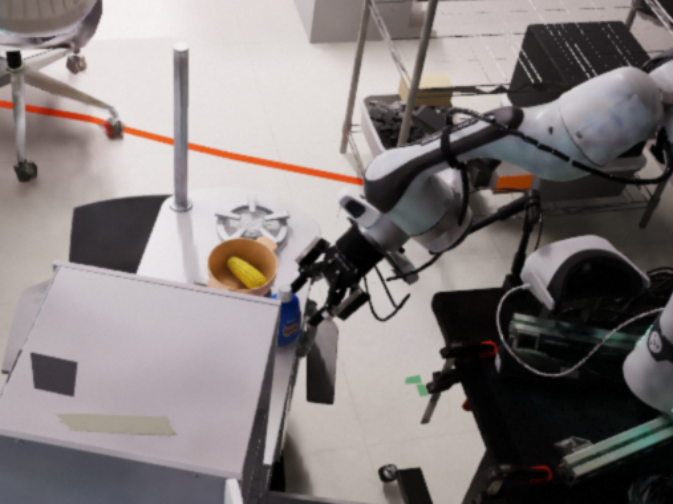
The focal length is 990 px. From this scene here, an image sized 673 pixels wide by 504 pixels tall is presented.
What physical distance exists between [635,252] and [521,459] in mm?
1696

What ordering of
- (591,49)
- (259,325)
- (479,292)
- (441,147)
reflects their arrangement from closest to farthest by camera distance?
(259,325) → (441,147) → (479,292) → (591,49)

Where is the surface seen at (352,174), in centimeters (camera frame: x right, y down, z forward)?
(5.3, -26.0, 332.0)

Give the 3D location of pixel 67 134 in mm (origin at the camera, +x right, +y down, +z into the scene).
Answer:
(-903, -394, 3285)

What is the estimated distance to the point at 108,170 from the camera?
3.19m

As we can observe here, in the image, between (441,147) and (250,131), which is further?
(250,131)

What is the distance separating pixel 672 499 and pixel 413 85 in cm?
132.8

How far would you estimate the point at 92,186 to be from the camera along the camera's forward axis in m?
3.13

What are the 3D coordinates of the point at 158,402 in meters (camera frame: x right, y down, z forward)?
(-0.198, 0.168, 1.099)

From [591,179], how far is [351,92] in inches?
31.66

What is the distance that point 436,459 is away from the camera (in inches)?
101.66

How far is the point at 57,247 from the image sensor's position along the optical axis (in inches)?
115.29

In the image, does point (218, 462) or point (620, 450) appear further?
point (620, 450)

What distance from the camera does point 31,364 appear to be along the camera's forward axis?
111.3cm

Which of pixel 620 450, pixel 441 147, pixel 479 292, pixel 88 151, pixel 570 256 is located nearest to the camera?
pixel 441 147

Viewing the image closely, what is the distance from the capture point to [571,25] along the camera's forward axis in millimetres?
3077

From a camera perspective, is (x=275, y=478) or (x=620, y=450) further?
(x=275, y=478)

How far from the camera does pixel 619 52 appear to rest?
3004mm

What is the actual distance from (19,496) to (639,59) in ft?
7.89

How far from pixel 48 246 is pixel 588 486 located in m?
1.83

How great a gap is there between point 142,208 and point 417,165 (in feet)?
2.59

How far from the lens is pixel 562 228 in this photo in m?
3.26

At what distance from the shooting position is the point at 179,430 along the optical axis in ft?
3.54
